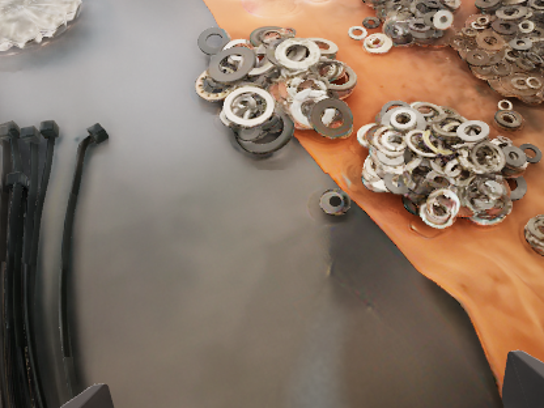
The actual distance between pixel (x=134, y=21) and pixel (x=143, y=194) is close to 132 millimeters.
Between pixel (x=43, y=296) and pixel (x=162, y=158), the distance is 84 millimeters.
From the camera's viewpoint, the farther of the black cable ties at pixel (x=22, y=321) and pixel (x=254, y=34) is pixel (x=254, y=34).
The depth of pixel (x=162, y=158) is 253 millimeters.
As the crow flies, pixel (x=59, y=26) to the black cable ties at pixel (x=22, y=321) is 177 millimeters.
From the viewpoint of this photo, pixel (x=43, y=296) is 220 millimeters away.
